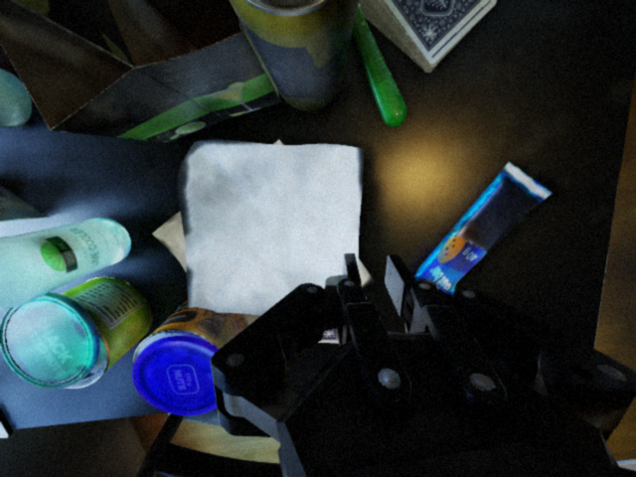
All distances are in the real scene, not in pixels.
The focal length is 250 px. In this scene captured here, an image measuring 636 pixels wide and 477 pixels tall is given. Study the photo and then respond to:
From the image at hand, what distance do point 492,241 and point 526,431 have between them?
0.216 metres

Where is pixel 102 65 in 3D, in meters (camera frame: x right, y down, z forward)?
(-0.153, -0.124, 0.180)

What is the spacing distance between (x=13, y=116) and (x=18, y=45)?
14.9 centimetres

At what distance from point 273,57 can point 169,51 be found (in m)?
0.087

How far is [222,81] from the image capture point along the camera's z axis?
0.154 meters

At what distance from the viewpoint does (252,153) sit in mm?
225

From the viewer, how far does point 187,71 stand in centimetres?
13.2

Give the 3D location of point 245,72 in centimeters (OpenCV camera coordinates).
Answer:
(-4.3, -9.9, 15.1)

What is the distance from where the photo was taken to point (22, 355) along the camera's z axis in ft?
0.715

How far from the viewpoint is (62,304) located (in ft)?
0.693

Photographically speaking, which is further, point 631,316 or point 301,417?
point 631,316

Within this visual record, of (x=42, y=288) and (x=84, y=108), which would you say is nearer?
(x=84, y=108)

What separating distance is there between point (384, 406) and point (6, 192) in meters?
0.380

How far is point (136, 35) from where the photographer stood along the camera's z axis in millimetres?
129

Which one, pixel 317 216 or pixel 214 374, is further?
pixel 317 216

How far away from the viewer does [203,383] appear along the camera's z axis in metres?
0.224

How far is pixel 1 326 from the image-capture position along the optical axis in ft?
0.706

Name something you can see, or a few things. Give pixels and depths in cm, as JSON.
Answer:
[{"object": "blue snack packet", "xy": [496, 217], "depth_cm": 23.3}, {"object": "green lidded container", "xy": [123, 305], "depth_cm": 25.1}]
